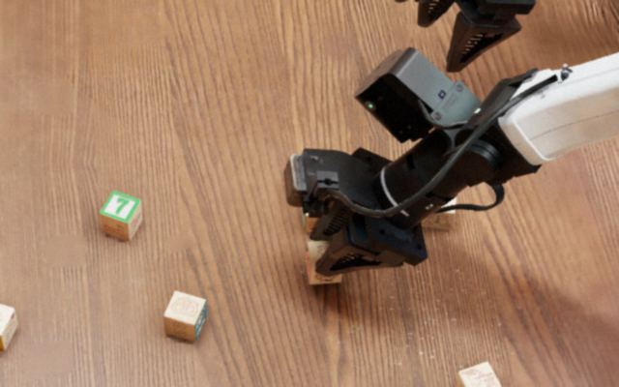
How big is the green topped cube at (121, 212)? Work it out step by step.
Physical size ≈ 4.1 cm
Opposite edges: (114, 235), (128, 195)
Size in the image = √((128 - 114)² + (235 - 195)²) = 42 px
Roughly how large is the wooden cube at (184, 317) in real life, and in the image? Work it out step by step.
Physical size ≈ 4.0 cm
Opposite edges: (179, 336), (191, 295)
Size in the image = √((191 - 179)² + (336 - 295)²) = 43 px
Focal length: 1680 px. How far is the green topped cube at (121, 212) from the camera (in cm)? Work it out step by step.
Distance = focal length × physical size / size in the image = 1680 × 4.1 / 42 = 164.0 cm
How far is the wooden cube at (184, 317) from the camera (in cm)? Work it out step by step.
Distance = focal length × physical size / size in the image = 1680 × 4.0 / 43 = 156.3 cm
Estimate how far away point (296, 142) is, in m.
1.666
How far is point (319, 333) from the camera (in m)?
1.532
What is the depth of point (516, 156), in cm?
133.2
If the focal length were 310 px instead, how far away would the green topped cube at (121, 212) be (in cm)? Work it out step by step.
Distance = focal length × physical size / size in the image = 310 × 4.1 / 42 = 30.3 cm
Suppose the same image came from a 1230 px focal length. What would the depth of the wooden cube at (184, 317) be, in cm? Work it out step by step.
Distance = focal length × physical size / size in the image = 1230 × 4.0 / 43 = 114.4 cm
